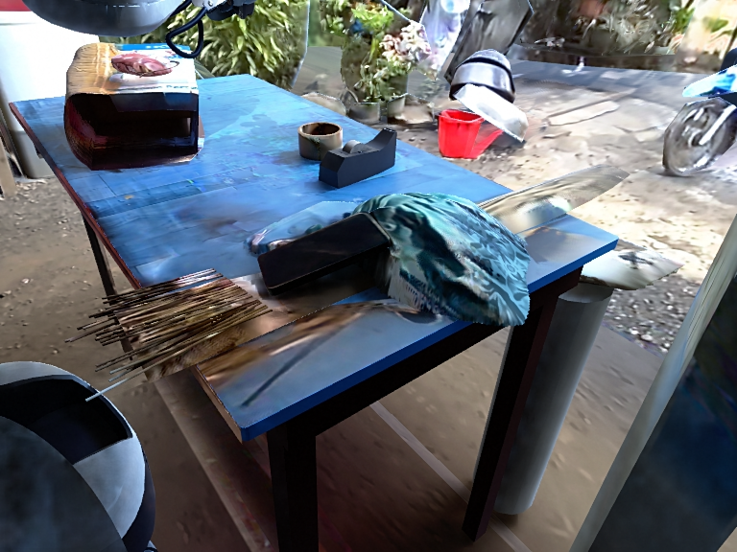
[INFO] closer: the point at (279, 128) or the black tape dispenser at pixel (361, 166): The black tape dispenser at pixel (361, 166)
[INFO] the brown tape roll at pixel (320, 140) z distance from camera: 92.2 cm
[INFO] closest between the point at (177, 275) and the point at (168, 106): The point at (177, 275)
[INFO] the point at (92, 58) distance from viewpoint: 97.4 cm
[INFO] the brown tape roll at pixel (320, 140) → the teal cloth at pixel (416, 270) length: 44.8 cm
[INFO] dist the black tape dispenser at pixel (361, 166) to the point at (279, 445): 49.7 cm
